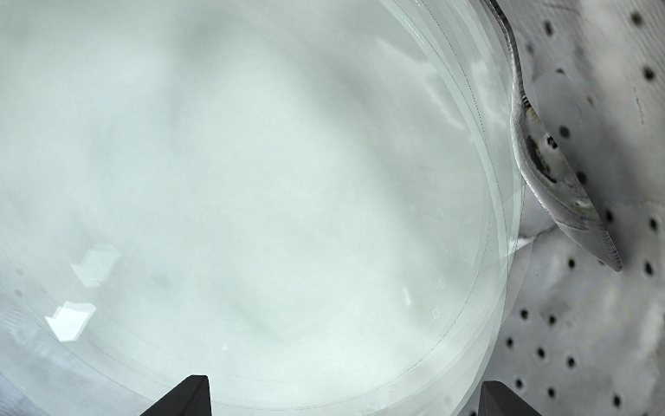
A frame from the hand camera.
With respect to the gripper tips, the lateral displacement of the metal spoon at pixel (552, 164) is 6 cm to the right.
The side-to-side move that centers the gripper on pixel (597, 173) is 8 cm to the right.
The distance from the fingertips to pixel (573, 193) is 11 cm.
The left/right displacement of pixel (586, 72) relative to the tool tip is 7 cm to the right.
